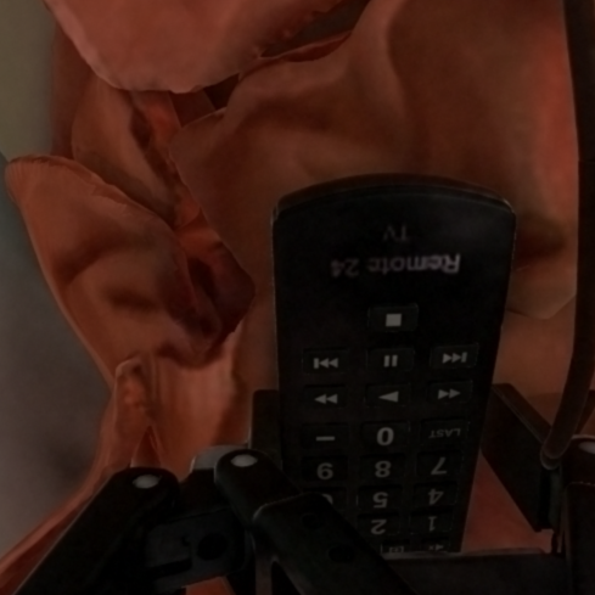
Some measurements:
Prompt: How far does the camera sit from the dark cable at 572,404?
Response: 105 millimeters

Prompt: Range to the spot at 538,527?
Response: 137 millimeters

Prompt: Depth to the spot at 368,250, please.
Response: 122 millimeters

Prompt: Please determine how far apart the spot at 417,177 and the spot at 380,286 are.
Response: 23 millimeters

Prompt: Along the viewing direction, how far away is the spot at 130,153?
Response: 200 millimeters

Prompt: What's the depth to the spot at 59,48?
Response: 265 millimeters

